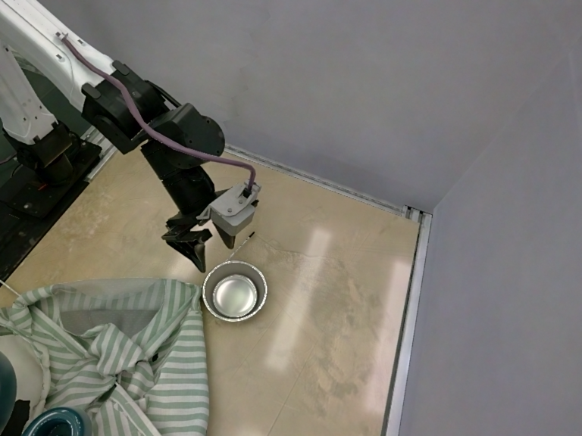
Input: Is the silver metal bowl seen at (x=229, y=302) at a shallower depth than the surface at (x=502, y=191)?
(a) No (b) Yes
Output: a
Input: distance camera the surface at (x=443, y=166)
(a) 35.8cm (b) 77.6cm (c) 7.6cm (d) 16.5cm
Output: b
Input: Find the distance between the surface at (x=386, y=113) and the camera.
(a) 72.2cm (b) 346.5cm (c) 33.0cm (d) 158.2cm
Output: a
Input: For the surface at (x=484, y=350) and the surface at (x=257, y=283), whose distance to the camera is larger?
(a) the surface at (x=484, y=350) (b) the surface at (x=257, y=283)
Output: b
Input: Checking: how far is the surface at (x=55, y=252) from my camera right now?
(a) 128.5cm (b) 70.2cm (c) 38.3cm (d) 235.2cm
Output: b
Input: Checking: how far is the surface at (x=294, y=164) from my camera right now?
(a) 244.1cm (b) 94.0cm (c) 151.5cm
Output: b
